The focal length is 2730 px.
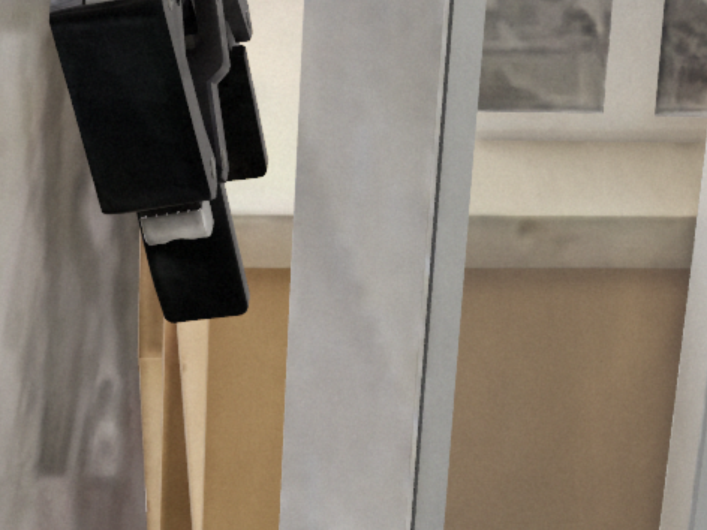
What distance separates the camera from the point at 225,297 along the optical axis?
0.687 m

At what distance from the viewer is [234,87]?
0.739 meters

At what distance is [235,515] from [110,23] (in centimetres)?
109.5

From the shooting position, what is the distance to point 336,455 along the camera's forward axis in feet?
2.676

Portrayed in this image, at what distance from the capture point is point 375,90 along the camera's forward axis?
2.468 feet

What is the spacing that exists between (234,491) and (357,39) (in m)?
0.954

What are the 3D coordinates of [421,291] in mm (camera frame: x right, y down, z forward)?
(19, 7, 758)

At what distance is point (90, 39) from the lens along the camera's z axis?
2.032ft

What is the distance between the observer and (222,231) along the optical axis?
67.7 centimetres

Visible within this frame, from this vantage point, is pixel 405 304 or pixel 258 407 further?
pixel 258 407

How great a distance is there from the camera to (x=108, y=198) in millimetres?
644

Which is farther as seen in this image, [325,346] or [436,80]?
[325,346]

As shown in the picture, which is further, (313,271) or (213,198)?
(313,271)

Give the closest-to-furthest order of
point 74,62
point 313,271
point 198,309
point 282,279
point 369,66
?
point 74,62
point 198,309
point 369,66
point 313,271
point 282,279

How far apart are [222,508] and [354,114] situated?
0.947 meters

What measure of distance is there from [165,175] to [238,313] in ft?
0.201

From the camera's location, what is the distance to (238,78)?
0.738 metres

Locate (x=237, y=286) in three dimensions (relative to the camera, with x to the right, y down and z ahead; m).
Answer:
(-0.029, 0.005, 0.685)

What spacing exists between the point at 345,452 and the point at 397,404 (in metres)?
0.037

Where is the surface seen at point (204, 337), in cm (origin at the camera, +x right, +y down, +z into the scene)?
(-11.1, 5.4, 204.1)

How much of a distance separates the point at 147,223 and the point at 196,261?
0.023 meters

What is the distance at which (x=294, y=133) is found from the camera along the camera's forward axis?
66.28 inches

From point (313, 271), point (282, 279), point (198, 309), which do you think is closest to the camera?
point (198, 309)
